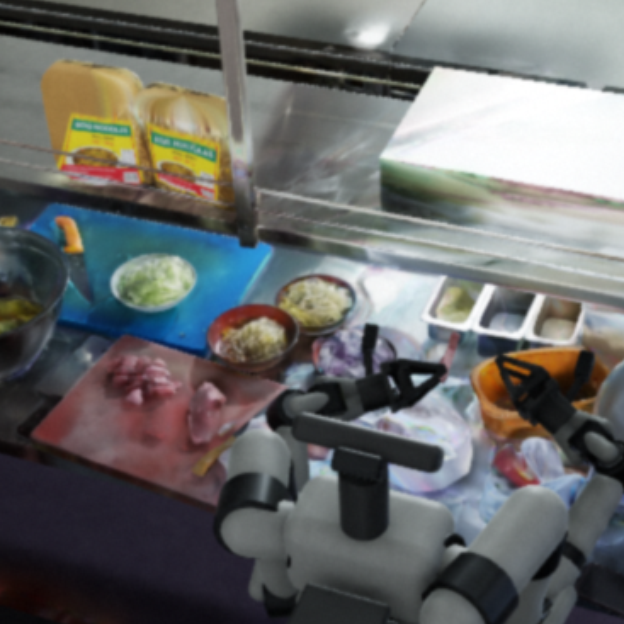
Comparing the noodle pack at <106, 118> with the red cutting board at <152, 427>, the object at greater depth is the red cutting board.
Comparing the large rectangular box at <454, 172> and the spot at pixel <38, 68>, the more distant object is the spot at pixel <38, 68>.
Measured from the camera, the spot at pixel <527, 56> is 10.5 feet away.
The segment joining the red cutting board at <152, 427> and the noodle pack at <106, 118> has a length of 2.0 feet.
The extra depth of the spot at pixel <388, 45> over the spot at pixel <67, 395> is 2.6 feet.
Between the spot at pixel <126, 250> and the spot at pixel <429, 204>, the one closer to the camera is the spot at pixel <429, 204>.
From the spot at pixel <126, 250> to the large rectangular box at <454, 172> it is 3.4 feet.
